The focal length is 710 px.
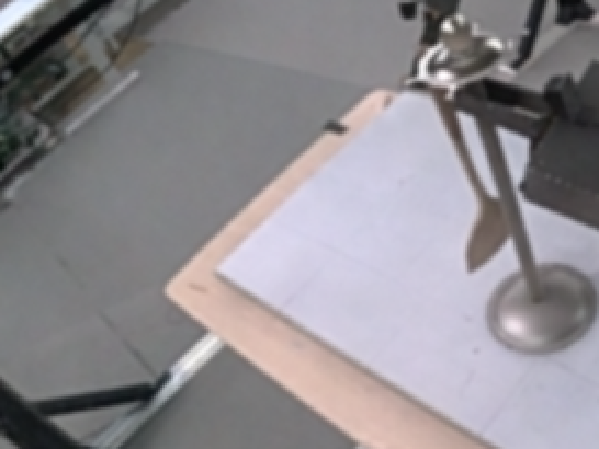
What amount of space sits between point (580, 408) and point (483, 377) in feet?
0.435

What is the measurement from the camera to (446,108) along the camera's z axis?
0.713 metres

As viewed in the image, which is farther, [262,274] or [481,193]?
[262,274]

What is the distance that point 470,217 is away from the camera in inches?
41.04

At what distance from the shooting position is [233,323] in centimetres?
114.4

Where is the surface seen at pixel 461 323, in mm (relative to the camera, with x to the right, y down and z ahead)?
(215, 130, 913)

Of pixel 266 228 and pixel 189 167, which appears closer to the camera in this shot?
pixel 266 228

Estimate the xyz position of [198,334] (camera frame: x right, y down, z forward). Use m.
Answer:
(-0.307, 0.325, 2.102)

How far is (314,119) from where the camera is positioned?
8.783ft

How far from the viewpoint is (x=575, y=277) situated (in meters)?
0.872

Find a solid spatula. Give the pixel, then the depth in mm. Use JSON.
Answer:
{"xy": [479, 244], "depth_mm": 830}

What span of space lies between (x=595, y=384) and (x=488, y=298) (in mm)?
205

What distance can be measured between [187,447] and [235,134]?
1419 mm

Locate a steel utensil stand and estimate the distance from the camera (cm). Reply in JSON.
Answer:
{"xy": [521, 305], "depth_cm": 86.4}

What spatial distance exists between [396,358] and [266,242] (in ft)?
1.244

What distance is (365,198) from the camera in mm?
1183

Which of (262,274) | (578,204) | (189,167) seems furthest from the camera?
(189,167)

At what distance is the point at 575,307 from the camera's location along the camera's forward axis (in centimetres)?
83.1

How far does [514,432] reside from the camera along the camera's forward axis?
0.766 metres
